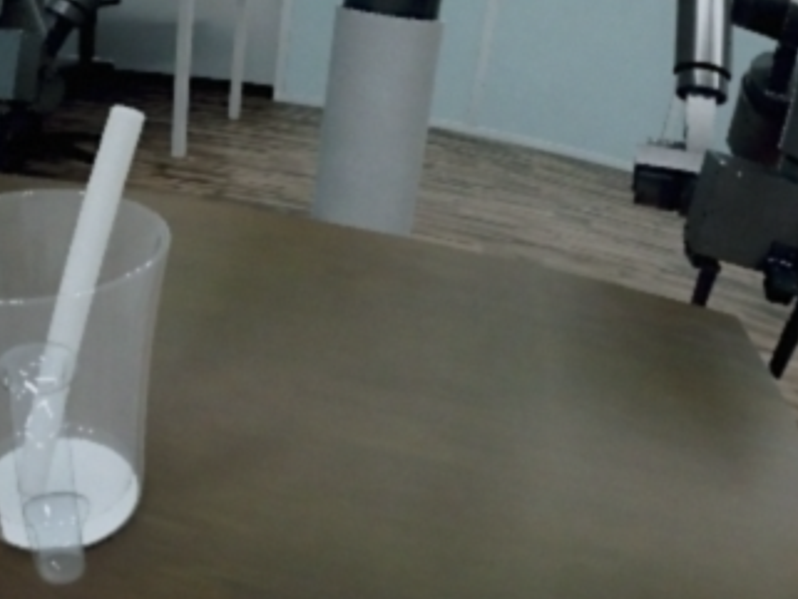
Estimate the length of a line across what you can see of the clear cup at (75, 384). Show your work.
Physical size ≈ 12.1 cm
Endpoints: (12, 191), (122, 526)
Apparent size = √((122 − 12)² + (526 − 191)²) = 353 px
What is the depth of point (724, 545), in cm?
27.1
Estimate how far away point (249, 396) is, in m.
0.328
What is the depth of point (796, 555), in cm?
26.8
